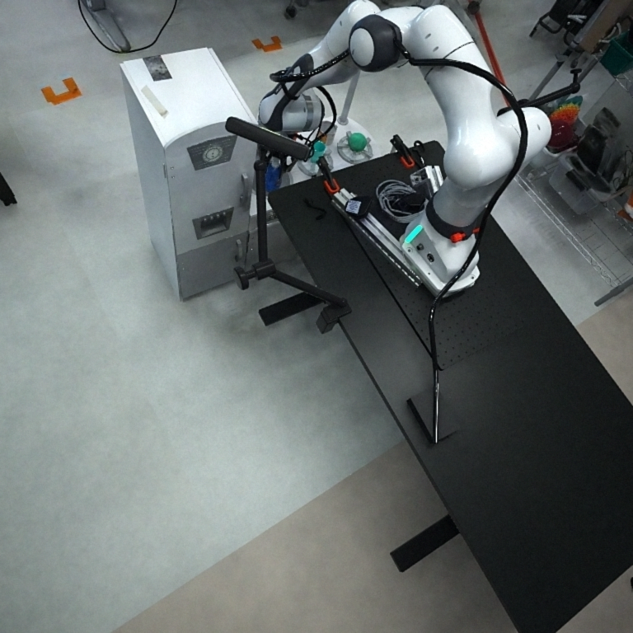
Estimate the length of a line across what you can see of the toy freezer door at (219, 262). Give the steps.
Physical span ≈ 25.0 cm
Endpoints: (179, 276), (244, 254)
Span in the image = sqrt((244 - 179)^2 + (276 - 254)^2) = 69 px
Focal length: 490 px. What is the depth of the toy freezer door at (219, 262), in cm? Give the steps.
Depth = focal length * physical span / span in the image = 490 * 25.0 / 69 = 177.5 cm
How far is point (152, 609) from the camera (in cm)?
148.0
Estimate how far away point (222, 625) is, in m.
1.497
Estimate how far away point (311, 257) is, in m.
1.274
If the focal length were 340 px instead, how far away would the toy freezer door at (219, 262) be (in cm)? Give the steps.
Depth = focal length * physical span / span in the image = 340 * 25.0 / 69 = 123.2 cm
